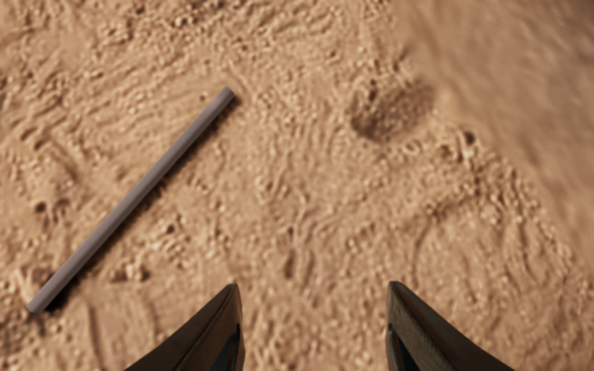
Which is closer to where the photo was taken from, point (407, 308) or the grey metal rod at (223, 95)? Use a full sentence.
Looking at point (407, 308) and the grey metal rod at (223, 95), the camera sits closer to point (407, 308).
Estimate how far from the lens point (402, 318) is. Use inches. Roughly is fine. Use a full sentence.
The range from the camera to point (402, 318) is 3 inches.
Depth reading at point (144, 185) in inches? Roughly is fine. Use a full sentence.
The camera is separated from point (144, 185) by 8 inches.
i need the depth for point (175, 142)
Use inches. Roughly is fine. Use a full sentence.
The z-distance from the camera to point (175, 142) is 9 inches.
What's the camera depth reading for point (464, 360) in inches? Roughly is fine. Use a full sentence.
Point (464, 360) lies at roughly 2 inches from the camera.
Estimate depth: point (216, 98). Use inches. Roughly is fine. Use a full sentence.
Along the camera's viewing axis, point (216, 98) is 9 inches out.
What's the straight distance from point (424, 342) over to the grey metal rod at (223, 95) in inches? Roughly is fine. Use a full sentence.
Measured point to point, point (424, 342) and the grey metal rod at (223, 95) are 8 inches apart.
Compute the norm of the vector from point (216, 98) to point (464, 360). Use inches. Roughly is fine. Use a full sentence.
Going straight from point (216, 98) to point (464, 360) covers 9 inches.
